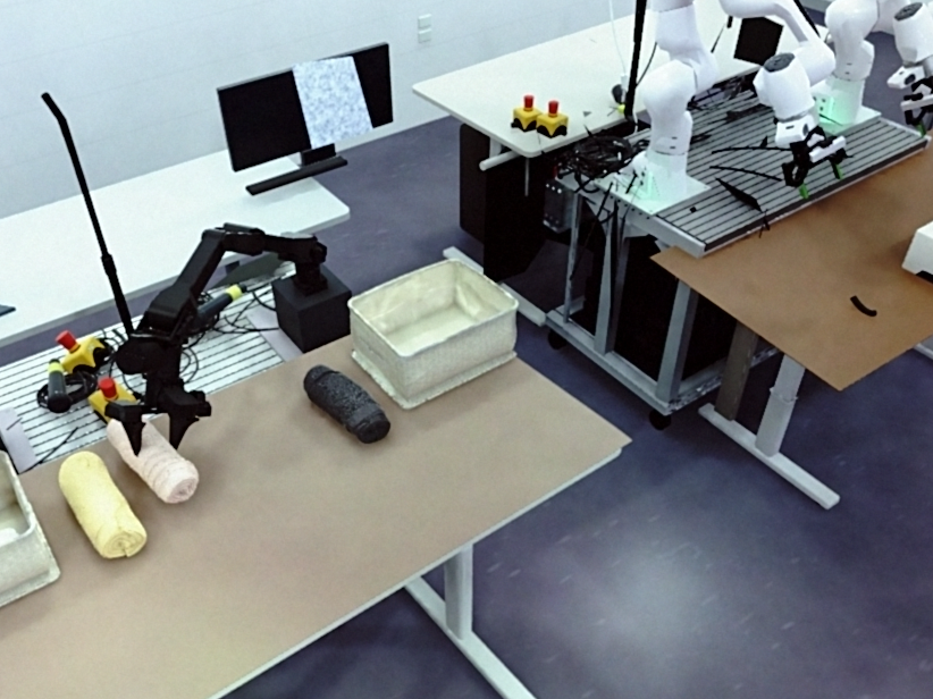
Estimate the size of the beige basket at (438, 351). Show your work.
Actual span ~ 34.4 cm
Edges: (358, 364), (508, 293)
Span in the image = sqrt((508 - 358)**2 + (364 - 293)**2) = 166 px
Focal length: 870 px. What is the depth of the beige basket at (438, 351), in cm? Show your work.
Depth = focal length * actual span / span in the image = 870 * 34.4 / 166 = 180.3 cm
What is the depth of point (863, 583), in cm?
243.6
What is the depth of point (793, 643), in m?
2.303
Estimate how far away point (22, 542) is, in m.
1.359
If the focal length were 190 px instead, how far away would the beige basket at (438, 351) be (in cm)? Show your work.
Depth = focal length * actual span / span in the image = 190 * 34.4 / 166 = 39.4 cm
